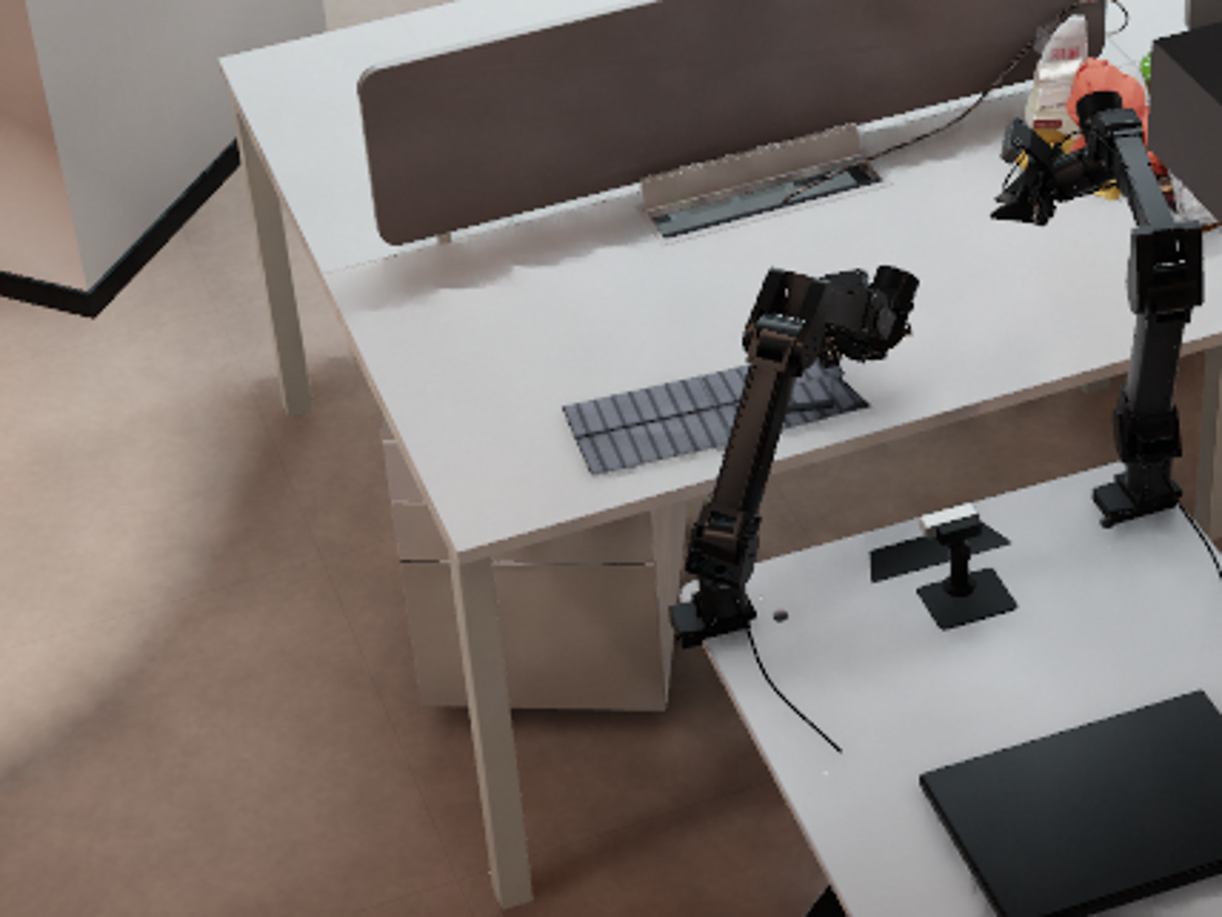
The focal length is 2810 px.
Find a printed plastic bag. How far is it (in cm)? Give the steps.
Location: (1052, 104)
Edge pixels: (1051, 128), (1063, 23)
Span in pixels = √((1063 − 1051)² + (128 − 23)²) = 106 px
True span ≈ 16.7 cm
Depth = focal length × true span ÷ span in pixels = 2810 × 16.7 ÷ 106 = 442.7 cm
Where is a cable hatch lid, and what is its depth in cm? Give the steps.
Location: (755, 178)
Edge pixels: (642, 199), (858, 143)
Span in pixels = √((858 − 642)² + (199 − 143)²) = 223 px
True span ≈ 36.8 cm
Depth = focal length × true span ÷ span in pixels = 2810 × 36.8 ÷ 223 = 463.7 cm
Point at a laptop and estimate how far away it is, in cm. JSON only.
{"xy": [1157, 815], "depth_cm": 328.7}
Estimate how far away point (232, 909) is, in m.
4.286
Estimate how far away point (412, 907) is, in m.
4.265
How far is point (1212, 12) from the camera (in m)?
4.658
